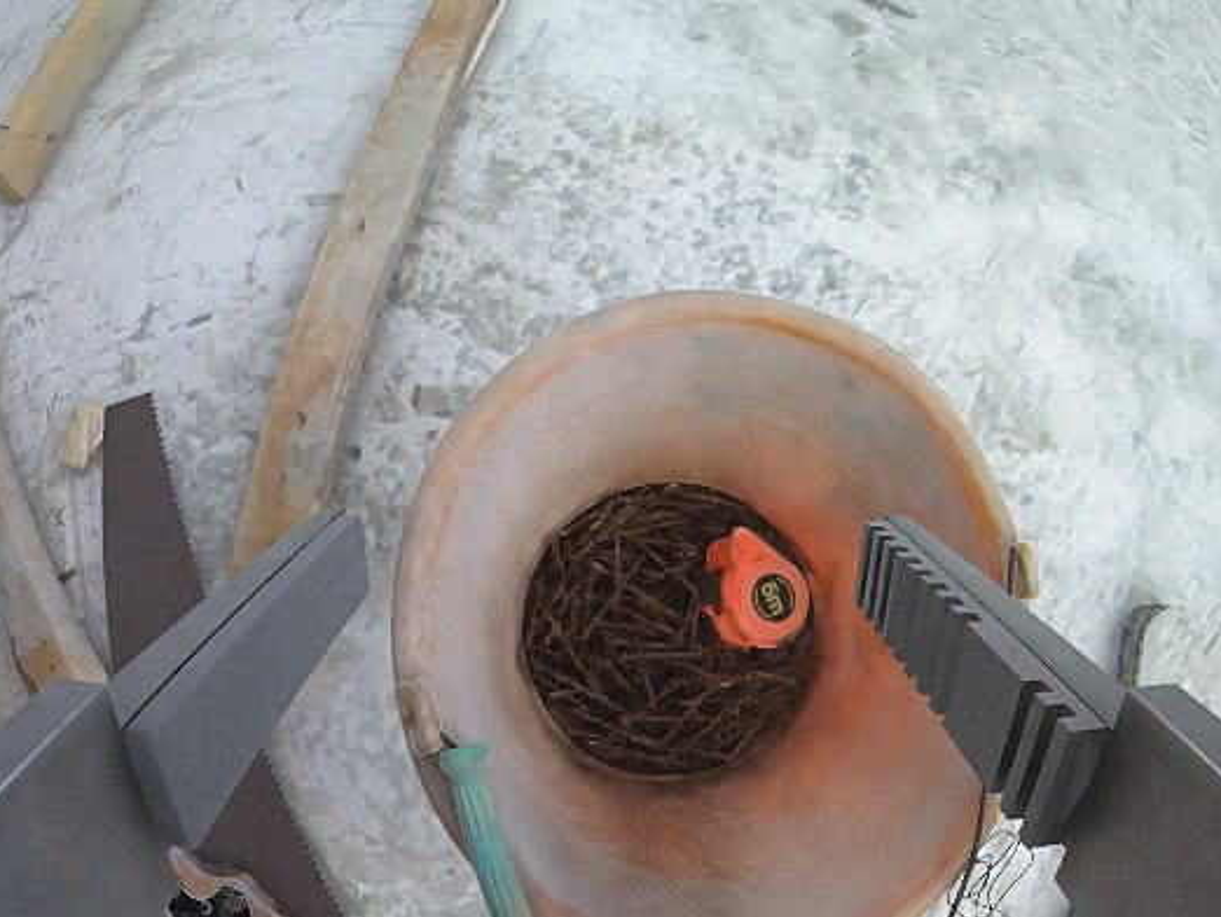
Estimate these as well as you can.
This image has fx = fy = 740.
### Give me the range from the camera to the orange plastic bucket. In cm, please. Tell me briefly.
The distance from the camera to the orange plastic bucket is 32.4 cm.

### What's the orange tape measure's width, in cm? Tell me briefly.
For the orange tape measure, the width is 7.2 cm.

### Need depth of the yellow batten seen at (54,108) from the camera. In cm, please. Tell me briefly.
Measured from the camera, the yellow batten seen at (54,108) is 40.6 cm away.

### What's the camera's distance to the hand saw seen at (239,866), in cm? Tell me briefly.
In camera coordinates, the hand saw seen at (239,866) has a depth of 40.4 cm.

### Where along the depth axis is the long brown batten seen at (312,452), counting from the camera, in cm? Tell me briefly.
Measured from the camera, the long brown batten seen at (312,452) is 42.0 cm away.

